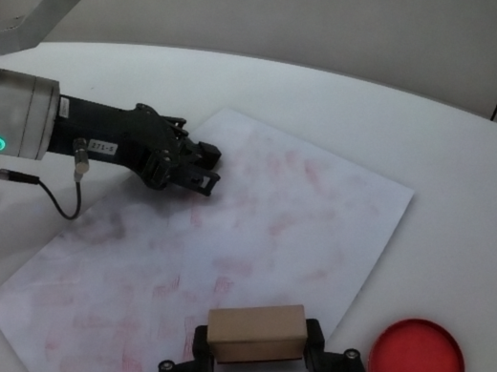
Q: Exceeds 9 centimeters in width: the tan rectangular block? Return a boolean.
A: False
